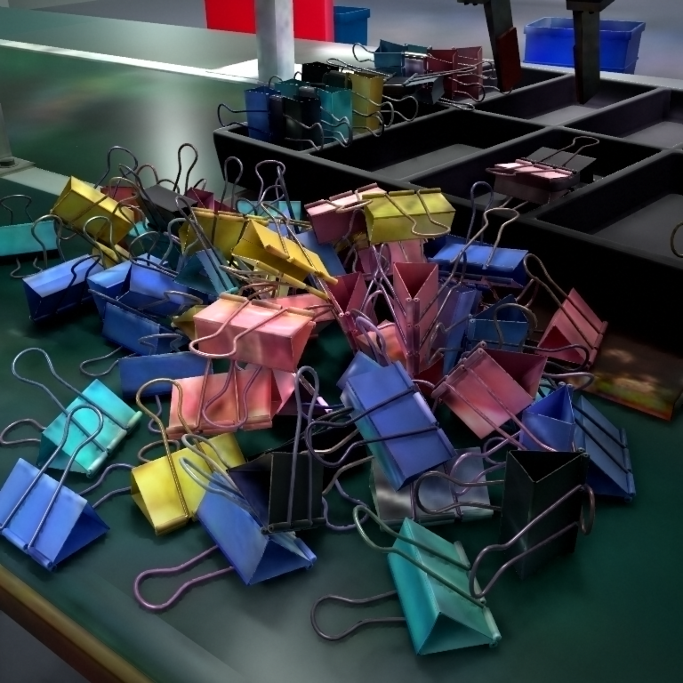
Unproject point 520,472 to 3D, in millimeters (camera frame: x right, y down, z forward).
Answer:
(72, 53, 325)

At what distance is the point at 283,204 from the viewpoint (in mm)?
649

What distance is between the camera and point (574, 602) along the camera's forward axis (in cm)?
32.9

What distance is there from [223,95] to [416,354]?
865mm

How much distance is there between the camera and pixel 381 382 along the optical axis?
1.222ft

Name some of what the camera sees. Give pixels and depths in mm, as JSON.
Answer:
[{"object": "teal binder clip", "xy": [124, 414], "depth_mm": 439}, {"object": "yellow clip", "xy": [88, 204], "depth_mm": 578}, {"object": "blue clip", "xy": [219, 510], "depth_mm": 355}]

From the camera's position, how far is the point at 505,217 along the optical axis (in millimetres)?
543

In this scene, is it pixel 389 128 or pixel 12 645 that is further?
pixel 12 645

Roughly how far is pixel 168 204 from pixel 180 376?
168mm

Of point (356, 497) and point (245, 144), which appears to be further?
point (245, 144)

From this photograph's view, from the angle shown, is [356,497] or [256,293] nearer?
[356,497]

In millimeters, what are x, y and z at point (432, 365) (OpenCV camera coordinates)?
(50, 14, 447)

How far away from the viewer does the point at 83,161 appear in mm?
900

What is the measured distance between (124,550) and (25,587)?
4.3 cm

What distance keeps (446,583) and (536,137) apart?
0.51 m

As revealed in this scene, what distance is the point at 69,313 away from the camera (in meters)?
0.56

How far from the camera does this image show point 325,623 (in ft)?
1.06

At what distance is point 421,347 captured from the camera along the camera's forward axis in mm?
428
